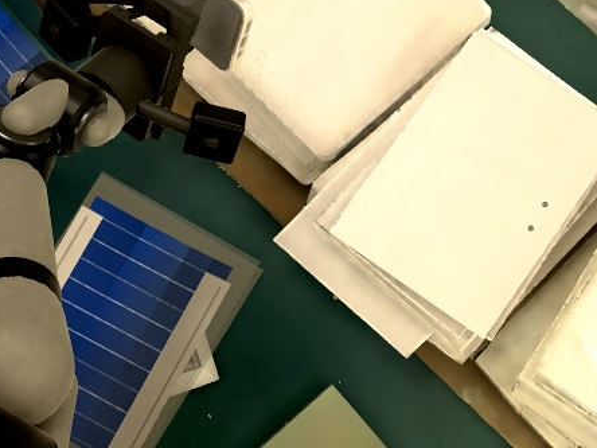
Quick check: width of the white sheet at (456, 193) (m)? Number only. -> 0.17
